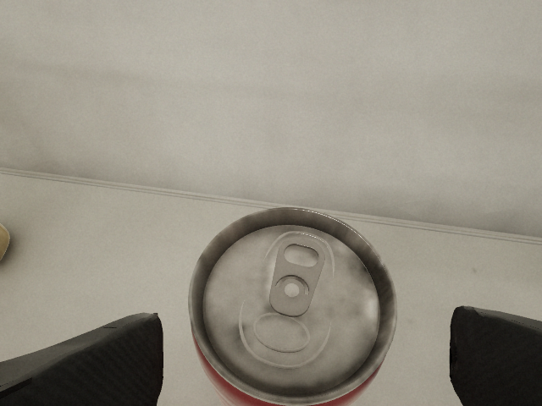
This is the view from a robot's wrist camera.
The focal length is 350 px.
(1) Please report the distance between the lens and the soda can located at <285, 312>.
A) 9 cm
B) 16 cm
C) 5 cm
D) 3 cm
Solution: A
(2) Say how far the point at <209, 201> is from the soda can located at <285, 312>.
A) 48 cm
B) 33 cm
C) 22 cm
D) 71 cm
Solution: C
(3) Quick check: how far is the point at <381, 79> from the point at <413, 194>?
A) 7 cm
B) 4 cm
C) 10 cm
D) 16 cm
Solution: C
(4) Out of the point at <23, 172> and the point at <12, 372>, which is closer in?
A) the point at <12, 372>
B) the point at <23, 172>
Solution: A
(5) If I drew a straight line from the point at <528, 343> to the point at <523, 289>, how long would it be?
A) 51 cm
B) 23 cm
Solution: B
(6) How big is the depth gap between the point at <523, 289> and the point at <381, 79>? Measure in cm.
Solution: 5 cm
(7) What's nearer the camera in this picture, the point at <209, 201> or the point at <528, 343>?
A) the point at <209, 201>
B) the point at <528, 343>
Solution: B
